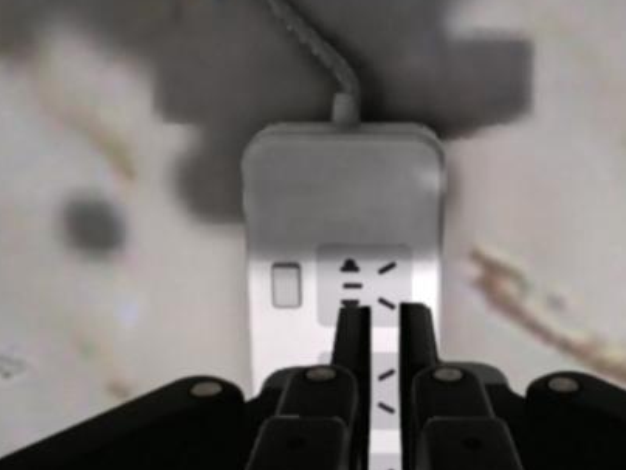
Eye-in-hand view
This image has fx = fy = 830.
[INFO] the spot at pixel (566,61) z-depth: 12.0 in
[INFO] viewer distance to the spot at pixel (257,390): 12.5 in
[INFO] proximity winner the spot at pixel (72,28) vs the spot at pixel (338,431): the spot at pixel (338,431)
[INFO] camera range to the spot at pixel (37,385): 14.2 in
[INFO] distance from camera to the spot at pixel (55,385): 14.1 in
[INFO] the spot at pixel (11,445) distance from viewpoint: 14.5 in
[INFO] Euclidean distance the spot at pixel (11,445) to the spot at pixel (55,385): 1.4 in
